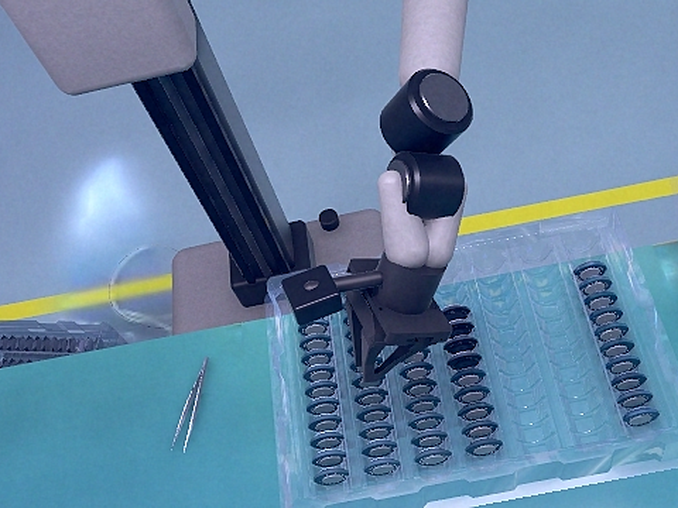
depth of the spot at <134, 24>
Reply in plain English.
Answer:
The spot at <134, 24> sits about 875 millimetres away.
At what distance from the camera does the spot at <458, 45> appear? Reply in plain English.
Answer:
It's about 713 millimetres away.
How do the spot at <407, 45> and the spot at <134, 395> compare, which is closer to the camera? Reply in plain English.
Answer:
The spot at <407, 45>.
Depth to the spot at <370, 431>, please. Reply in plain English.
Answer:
861 millimetres.
